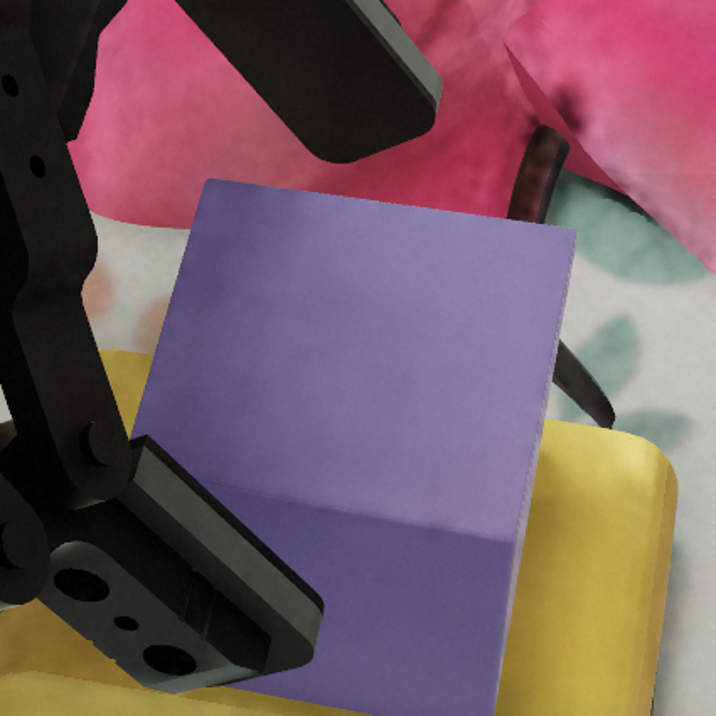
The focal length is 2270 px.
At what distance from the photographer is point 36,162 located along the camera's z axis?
242 millimetres

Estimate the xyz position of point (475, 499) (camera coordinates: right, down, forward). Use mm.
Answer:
(15, 18, 282)

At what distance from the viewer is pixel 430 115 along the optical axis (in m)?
0.33

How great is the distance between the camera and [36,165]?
242mm

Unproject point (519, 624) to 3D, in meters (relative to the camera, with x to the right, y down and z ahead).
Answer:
(0.023, 0.039, 0.328)

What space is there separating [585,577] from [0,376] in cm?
12.2

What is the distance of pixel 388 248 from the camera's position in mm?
307

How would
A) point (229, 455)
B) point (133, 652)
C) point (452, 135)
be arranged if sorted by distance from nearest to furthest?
point (133, 652)
point (229, 455)
point (452, 135)

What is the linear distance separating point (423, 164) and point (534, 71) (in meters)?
0.03

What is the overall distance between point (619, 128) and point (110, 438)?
0.617 ft

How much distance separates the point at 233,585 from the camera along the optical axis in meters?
0.26

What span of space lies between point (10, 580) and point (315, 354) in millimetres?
77

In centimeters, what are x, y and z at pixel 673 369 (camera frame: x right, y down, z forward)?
(5.5, 0.2, 39.3)

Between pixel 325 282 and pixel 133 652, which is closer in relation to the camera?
pixel 133 652

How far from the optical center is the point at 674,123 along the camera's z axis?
40.6cm

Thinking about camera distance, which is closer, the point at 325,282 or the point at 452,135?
the point at 325,282

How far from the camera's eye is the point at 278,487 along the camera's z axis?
0.925 ft

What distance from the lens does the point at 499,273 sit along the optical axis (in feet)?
1.00

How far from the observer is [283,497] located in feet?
0.92

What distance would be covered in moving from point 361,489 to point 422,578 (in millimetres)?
16

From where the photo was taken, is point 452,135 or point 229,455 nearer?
point 229,455

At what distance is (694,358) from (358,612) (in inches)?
4.64

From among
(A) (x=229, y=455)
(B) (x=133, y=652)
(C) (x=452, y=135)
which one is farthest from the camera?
(C) (x=452, y=135)
